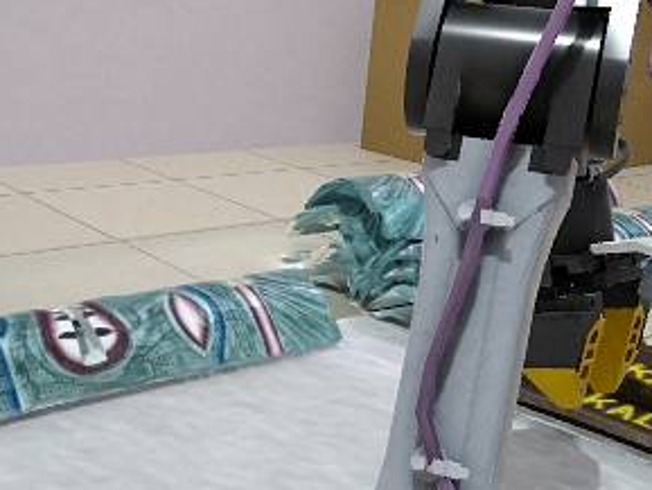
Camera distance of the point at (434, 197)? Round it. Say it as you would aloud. forty-six centimetres
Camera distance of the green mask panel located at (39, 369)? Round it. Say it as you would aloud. ninety-three centimetres
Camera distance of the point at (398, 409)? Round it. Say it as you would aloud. forty-five centimetres
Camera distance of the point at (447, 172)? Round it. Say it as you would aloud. forty-five centimetres
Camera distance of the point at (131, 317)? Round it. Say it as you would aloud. one hundred two centimetres
